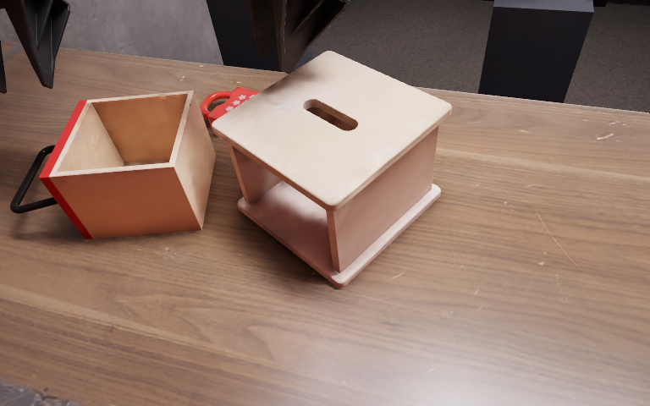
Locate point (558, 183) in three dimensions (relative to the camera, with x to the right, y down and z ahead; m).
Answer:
(0.234, -0.020, 0.487)

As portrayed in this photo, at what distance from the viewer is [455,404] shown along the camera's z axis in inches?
13.90

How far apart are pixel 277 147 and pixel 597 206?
0.312m

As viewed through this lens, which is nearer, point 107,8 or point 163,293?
point 163,293

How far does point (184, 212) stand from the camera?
1.526 feet

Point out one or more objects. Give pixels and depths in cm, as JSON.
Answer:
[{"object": "wooden drawer", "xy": [127, 172], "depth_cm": 42.3}, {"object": "wooden box", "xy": [344, 178], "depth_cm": 36.1}]

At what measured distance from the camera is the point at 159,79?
680 mm

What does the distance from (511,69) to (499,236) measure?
0.461m

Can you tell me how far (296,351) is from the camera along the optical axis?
391 millimetres

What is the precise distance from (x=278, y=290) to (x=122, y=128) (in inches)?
10.06

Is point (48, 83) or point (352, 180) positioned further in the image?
point (48, 83)

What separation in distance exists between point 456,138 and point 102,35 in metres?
1.051

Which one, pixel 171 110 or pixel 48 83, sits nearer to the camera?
pixel 48 83

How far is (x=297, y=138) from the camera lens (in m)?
0.397

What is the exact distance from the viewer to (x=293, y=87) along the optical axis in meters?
0.445

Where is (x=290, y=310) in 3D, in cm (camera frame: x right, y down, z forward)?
(-2.9, 9.3, 41.6)

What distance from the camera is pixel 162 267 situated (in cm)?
45.9

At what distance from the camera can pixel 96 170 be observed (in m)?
0.425
